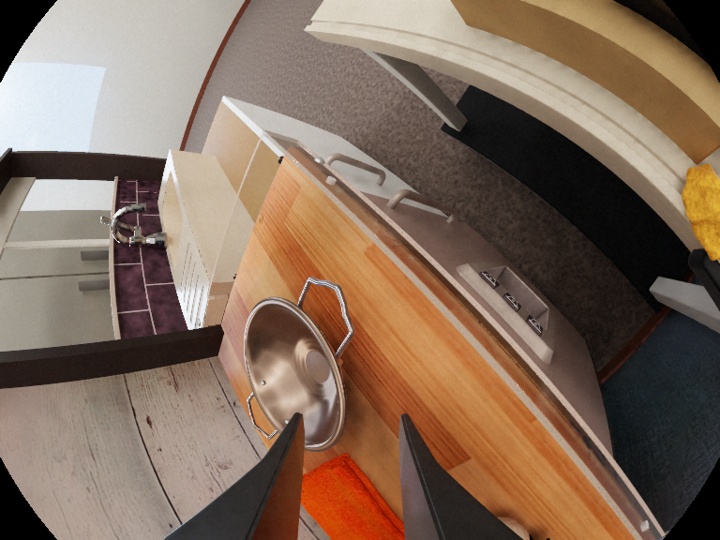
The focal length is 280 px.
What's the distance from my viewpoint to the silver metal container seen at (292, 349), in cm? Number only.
19.0
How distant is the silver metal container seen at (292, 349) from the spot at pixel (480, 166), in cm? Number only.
55.4
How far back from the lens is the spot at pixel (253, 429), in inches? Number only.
10.1
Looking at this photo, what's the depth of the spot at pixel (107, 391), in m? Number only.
0.183
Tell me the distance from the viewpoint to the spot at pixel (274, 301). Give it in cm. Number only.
15.6
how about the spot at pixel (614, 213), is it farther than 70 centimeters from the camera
No.
